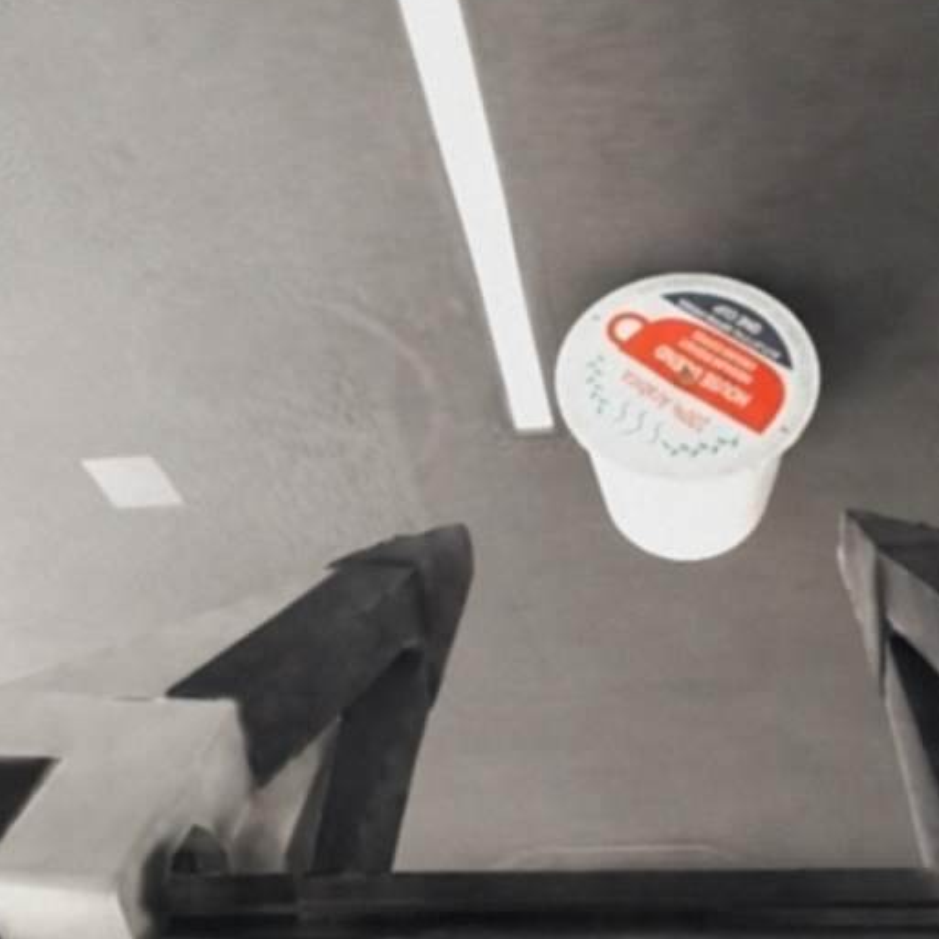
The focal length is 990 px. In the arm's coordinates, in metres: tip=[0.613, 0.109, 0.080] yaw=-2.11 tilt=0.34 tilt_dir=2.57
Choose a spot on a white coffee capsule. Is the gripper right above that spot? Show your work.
White coffee capsule: pixel (709, 388)
Where the gripper would land: (648, 307)
Offset right in the picture ~ 0.011 m
Offset up in the picture ~ -0.003 m
Picture right, in the arm's axes = (cos(yaw), sin(yaw)) = (cos(-2.11), sin(-2.11)) = (-0.513, -0.858)
Picture up, in the arm's axes = (-sin(yaw), cos(yaw)) = (0.858, -0.513)
Move = offset right * picture right + offset up * picture up = 0.011 * (-0.513, -0.858) + (-0.003) * (0.858, -0.513) = (-0.008, -0.008) m
Target = tip + move = (0.613, 0.109) + (-0.008, -0.008) = (0.605, 0.101) m
Distance to move = sqrt((-0.008)**2 + (-0.008)**2) = 0.011 m
Lined up (within 0.02 m)? 0.011 < 0.02, so yes
